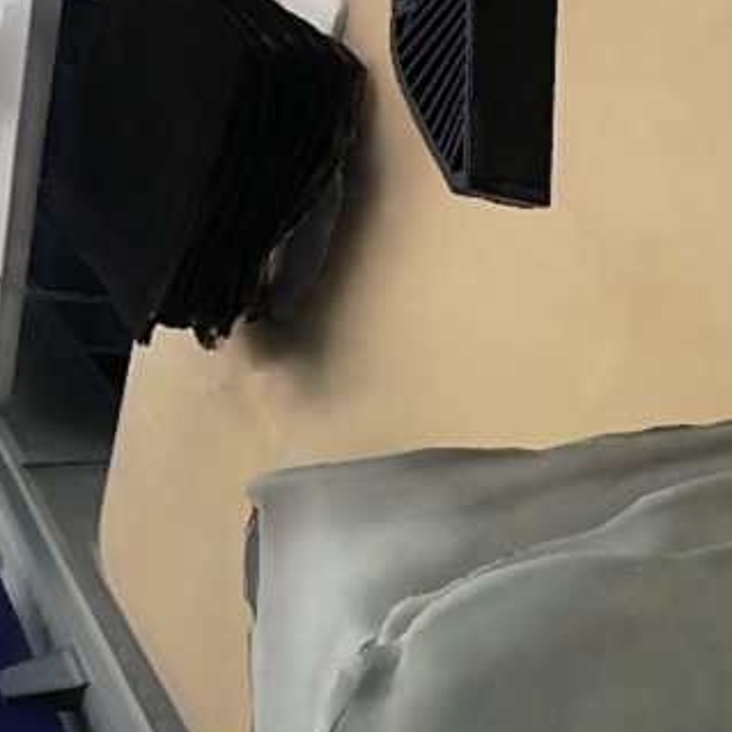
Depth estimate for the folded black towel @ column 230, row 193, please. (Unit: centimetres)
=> 45.4
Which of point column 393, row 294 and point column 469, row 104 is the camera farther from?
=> point column 393, row 294
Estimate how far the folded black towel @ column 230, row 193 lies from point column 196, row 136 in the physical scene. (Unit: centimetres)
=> 3.2
